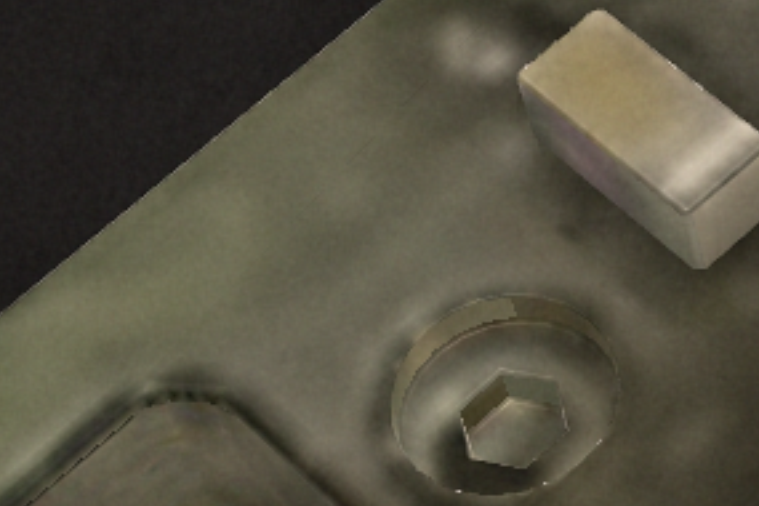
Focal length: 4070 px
approx. length of the small metal block at (637, 145) ... 20mm.
the small metal block at (637, 145) depth value ... 296mm.
